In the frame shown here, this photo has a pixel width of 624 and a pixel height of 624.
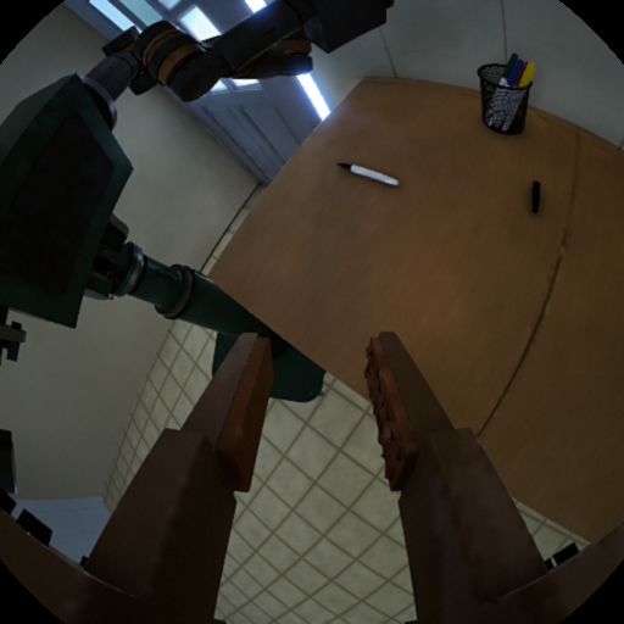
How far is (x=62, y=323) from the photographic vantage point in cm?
29.3

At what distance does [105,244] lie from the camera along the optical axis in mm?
417

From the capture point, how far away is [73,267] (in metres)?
0.30

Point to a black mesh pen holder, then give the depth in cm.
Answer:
(518, 129), 29.2 cm

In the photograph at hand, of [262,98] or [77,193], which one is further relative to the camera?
[262,98]

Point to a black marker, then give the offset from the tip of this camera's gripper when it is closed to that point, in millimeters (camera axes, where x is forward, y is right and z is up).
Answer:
(365, 172), offset (321, 82, 232)

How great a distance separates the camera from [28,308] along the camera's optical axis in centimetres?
22.1

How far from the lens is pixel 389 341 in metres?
0.06

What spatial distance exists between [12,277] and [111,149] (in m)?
0.27

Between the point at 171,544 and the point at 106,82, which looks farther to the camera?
the point at 106,82

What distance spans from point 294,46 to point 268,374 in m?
0.54

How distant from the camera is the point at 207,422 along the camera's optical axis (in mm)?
39

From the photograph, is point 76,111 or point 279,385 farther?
point 279,385

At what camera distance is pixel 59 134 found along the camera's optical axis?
0.20 m

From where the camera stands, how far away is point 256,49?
164mm

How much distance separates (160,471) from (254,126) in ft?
4.07

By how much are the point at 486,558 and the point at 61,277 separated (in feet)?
1.53

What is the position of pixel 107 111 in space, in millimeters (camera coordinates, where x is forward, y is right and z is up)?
(278, -341, 334)

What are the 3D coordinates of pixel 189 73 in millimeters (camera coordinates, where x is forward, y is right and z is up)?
(158, -107, 207)
